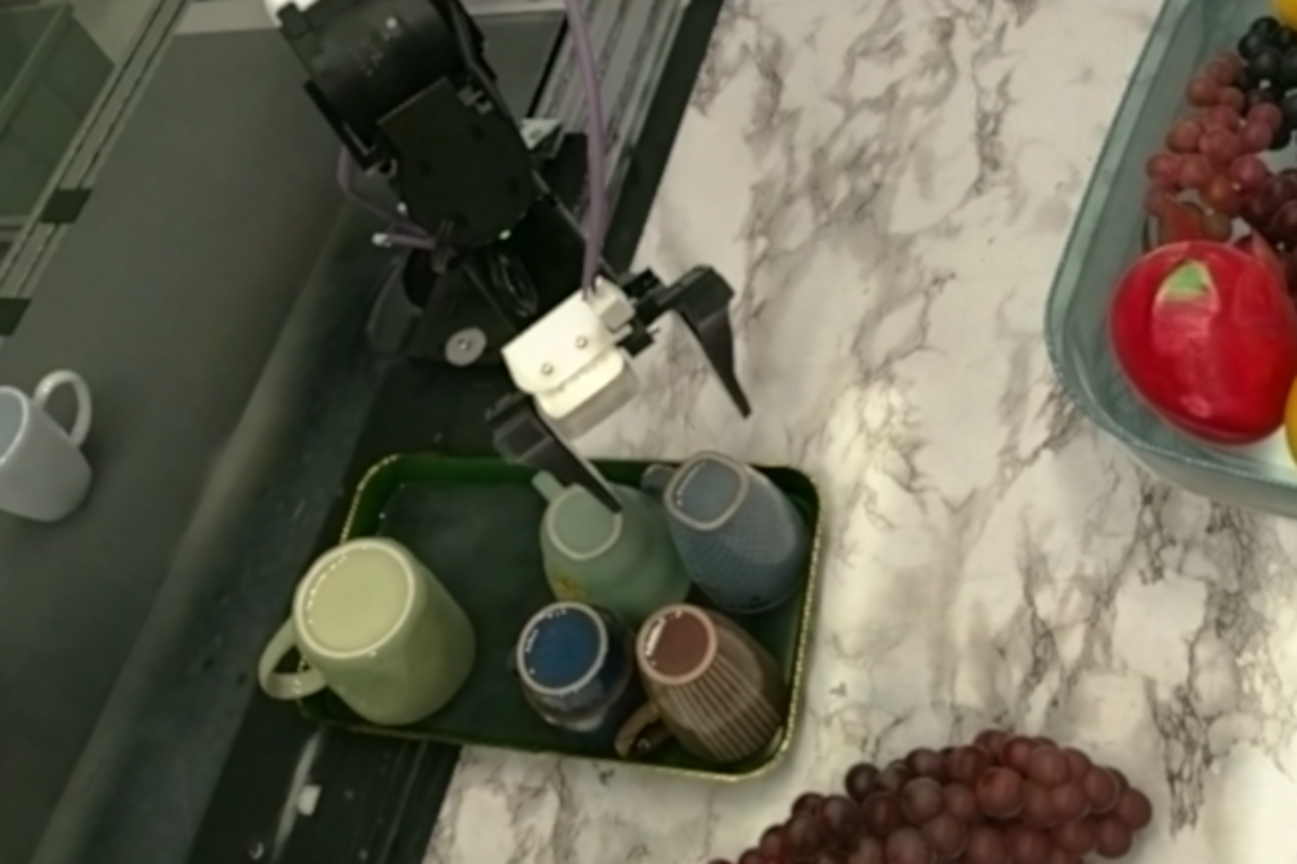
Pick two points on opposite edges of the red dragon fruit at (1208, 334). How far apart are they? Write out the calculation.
Actual size ≈ 9.4 cm
Endpoints: (1171, 424), (1243, 253)
Size in the image = sqrt((1243 - 1171)^2 + (424 - 253)^2) = 186 px
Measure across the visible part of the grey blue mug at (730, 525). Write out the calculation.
Actual size ≈ 6.4 cm
Endpoints: (680, 554), (783, 496)
Size in the image = sqrt((783 - 680)^2 + (554 - 496)^2) = 118 px
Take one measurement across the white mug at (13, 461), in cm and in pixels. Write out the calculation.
Actual size ≈ 9.0 cm
Endpoints: (13, 389), (13, 512)
Size in the image = 512 - 389 = 123 px
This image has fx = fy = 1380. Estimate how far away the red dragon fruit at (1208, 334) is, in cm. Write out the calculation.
Depth = focal length * actual size / size in the image = 1380 * 9.4 / 186 = 69.7 cm
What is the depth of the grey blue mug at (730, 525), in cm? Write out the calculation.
Depth = focal length * actual size / size in the image = 1380 * 6.4 / 118 = 74.8 cm
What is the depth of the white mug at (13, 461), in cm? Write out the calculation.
Depth = focal length * actual size / size in the image = 1380 * 9.0 / 123 = 101.0 cm
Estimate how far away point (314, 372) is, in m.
1.027
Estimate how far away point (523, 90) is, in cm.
111.0
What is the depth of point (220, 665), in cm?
91.0
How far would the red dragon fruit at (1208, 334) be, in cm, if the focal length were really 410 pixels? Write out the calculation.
Depth = focal length * actual size / size in the image = 410 * 9.4 / 186 = 20.7 cm
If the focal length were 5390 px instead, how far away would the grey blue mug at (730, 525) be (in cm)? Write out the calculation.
Depth = focal length * actual size / size in the image = 5390 * 6.4 / 118 = 292.3 cm
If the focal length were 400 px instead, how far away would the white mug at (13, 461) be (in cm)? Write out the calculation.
Depth = focal length * actual size / size in the image = 400 * 9.0 / 123 = 29.3 cm
